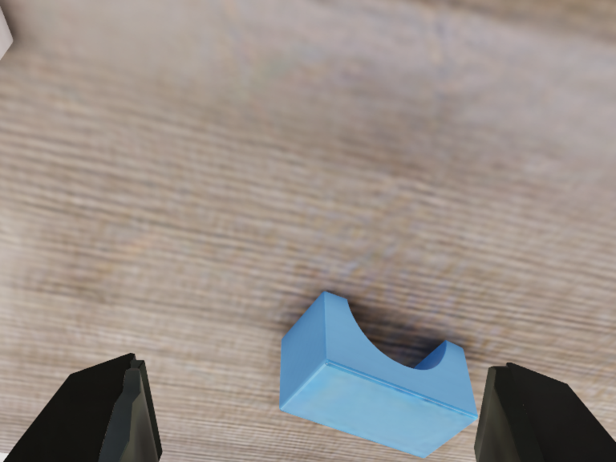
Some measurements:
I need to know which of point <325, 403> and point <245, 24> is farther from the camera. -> point <325, 403>
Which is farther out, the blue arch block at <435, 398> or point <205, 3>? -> the blue arch block at <435, 398>
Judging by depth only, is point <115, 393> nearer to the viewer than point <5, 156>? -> yes
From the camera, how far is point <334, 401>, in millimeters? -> ~214 mm
